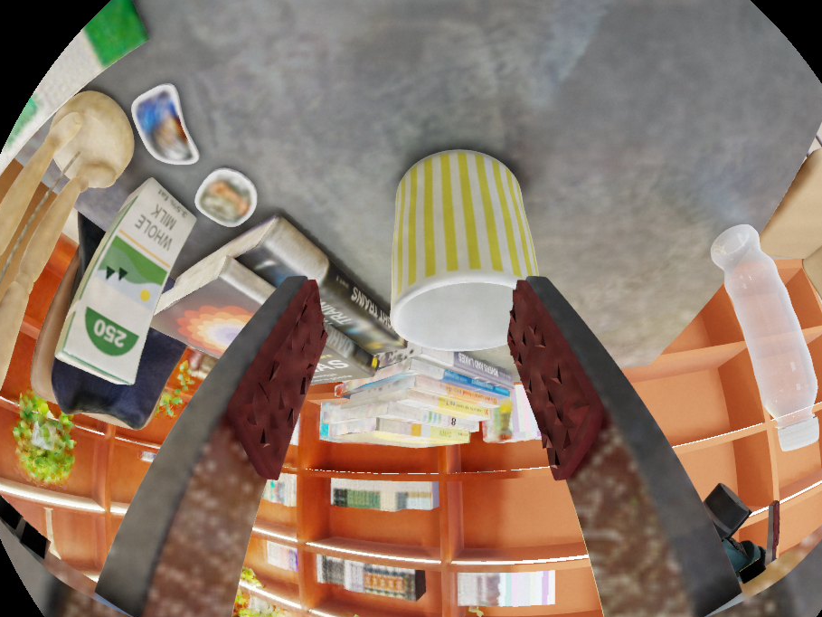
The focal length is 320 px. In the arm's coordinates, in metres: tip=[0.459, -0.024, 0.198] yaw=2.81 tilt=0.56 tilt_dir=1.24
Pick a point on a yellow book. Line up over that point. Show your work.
Yellow book: pixel (453, 407)
Where the gripper would land: (419, 82)
Offset right in the image ≈ 0.050 m
Offset up in the image ≈ -0.413 m
Image right, in the arm's axes = (cos(yaw), sin(yaw)) = (cos(2.81), sin(2.81)) = (-0.946, 0.326)
Image up, in the arm's axes = (-sin(yaw), cos(yaw)) = (-0.326, -0.946)
Move = offset right * image right + offset up * image up = 0.050 * (-0.946, 0.326) + (-0.413) * (-0.326, -0.946) = (0.087, 0.407) m
New position = tip + move = (0.459, -0.024) + (0.087, 0.407) = (0.546, 0.383) m
Length of the move = sqrt(0.087^2 + 0.407^2) = 0.416 m
Already lined up (within 0.02 m)? 0.416 >= 0.02, so no
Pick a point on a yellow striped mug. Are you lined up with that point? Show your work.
Yellow striped mug: pixel (454, 250)
Where the gripper would land: (419, 82)
Offset right in the image ≈ 0.016 m
Offset up in the image ≈ -0.042 m
Image right, in the arm's axes = (cos(yaw), sin(yaw)) = (cos(2.81), sin(2.81)) = (-0.946, 0.326)
Image up, in the arm's axes = (-sin(yaw), cos(yaw)) = (-0.326, -0.946)
Move = offset right * image right + offset up * image up = 0.016 * (-0.946, 0.326) + (-0.042) * (-0.326, -0.946) = (-0.001, 0.045) m
New position = tip + move = (0.459, -0.024) + (-0.001, 0.045) = (0.458, 0.021) m
Length of the move = sqrt((-0.001)^2 + 0.045^2) = 0.045 m
Lined up (within 0.02 m)? 0.045 >= 0.02, so no
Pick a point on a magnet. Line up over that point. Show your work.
Magnet: pixel (163, 104)
Where the gripper would land: (419, 82)
Offset right in the image ≈ -0.141 m
Offset up in the image ≈ 0.020 m (measured in the arm's xy plane; from this camera angle, the point appears below the landing spot)
Image right, in the arm's axes = (cos(yaw), sin(yaw)) = (cos(2.81), sin(2.81)) = (-0.946, 0.326)
Image up, in the arm's axes = (-sin(yaw), cos(yaw)) = (-0.326, -0.946)
Move = offset right * image right + offset up * image up = -0.141 * (-0.946, 0.326) + 0.020 * (-0.326, -0.946) = (0.127, -0.065) m
New position = tip + move = (0.459, -0.024) + (0.127, -0.065) = (0.586, -0.089) m
Length of the move = sqrt(0.127^2 + (-0.065)^2) = 0.143 m
Already lined up (within 0.02 m)? 0.143 >= 0.02, so no
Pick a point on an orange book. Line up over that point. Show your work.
Orange book: pixel (474, 399)
Where the gripper would land: (419, 82)
Offset right in the image ≈ 0.085 m
Offset up in the image ≈ -0.429 m
Image right, in the arm's axes = (cos(yaw), sin(yaw)) = (cos(2.81), sin(2.81)) = (-0.946, 0.326)
Image up, in the arm's axes = (-sin(yaw), cos(yaw)) = (-0.326, -0.946)
Move = offset right * image right + offset up * image up = 0.085 * (-0.946, 0.326) + (-0.429) * (-0.326, -0.946) = (0.059, 0.434) m
New position = tip + move = (0.459, -0.024) + (0.059, 0.434) = (0.518, 0.410) m
Length of the move = sqrt(0.059^2 + 0.434^2) = 0.438 m
Already lined up (within 0.02 m)? 0.438 >= 0.02, so no
